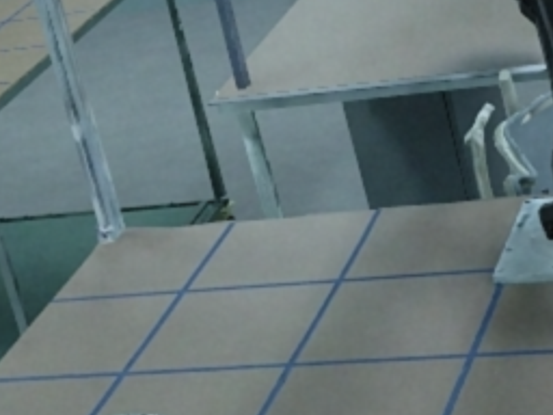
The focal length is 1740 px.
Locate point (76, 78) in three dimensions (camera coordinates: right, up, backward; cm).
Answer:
(-30.7, 19.7, -268.0)

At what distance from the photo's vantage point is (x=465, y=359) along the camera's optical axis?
84.55 inches

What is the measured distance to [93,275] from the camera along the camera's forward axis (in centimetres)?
266.1

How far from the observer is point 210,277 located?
255.5 centimetres

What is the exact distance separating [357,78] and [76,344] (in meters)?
1.02

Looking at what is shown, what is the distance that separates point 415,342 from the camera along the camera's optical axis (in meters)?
2.22

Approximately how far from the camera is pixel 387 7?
3.64m

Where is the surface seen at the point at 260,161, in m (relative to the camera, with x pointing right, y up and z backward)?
(-0.032, 0.090, -3.390)

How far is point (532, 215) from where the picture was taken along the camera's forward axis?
2471mm

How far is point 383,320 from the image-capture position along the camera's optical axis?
2.30 metres

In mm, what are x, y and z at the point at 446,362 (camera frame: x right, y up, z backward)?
(211, -192, -2154)

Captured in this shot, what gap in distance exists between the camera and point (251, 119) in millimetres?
3362

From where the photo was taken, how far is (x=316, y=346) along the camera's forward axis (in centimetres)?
227.1
